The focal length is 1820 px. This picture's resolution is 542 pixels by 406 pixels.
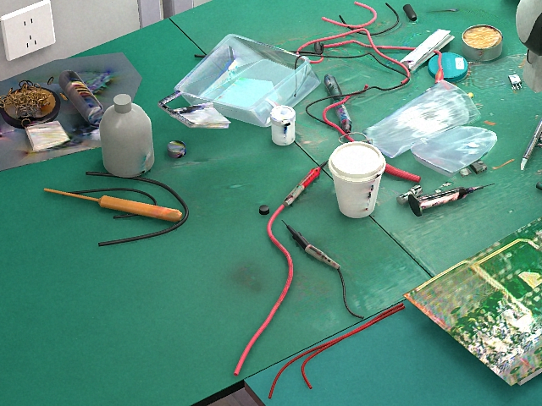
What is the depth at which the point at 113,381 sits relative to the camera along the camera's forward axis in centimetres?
244.5

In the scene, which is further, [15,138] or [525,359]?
[15,138]

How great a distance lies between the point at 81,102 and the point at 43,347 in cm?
48.5

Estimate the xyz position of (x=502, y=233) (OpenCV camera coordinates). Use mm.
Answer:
(335, 45, 2636)

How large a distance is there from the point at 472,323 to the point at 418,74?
0.59 metres

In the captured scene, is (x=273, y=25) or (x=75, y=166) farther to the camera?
(x=273, y=25)

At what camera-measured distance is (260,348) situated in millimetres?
2482

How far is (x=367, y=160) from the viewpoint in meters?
2.62

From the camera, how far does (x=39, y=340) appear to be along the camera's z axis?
2505 mm

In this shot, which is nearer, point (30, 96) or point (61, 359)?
point (61, 359)

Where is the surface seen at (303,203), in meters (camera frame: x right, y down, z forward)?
(0.048, 0.001, 2.695)

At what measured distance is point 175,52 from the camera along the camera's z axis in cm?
297.0

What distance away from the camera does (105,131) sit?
269.9cm

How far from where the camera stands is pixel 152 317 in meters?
2.53

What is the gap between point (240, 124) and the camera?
9.288 ft

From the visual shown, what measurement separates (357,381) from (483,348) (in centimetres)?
17.2

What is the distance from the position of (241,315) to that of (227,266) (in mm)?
98
